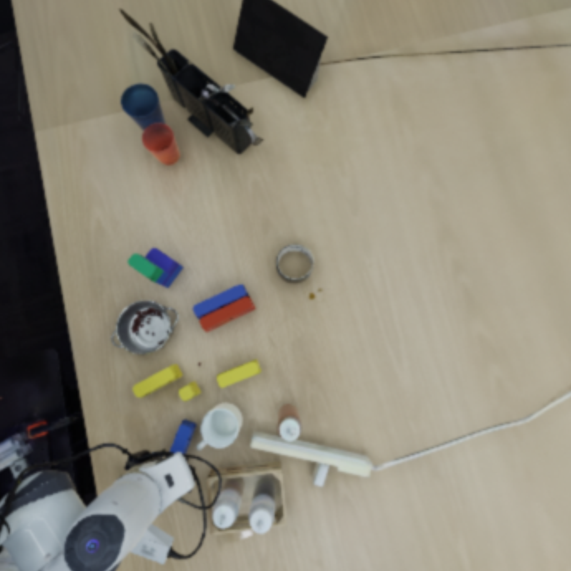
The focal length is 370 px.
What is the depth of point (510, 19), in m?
1.013
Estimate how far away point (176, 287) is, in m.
0.891
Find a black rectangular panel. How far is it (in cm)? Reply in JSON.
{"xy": [260, 28], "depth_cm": 91.4}
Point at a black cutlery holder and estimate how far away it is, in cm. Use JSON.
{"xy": [196, 86], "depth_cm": 92.6}
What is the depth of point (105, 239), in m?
0.908
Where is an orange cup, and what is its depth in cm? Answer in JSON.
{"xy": [166, 143], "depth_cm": 93.5}
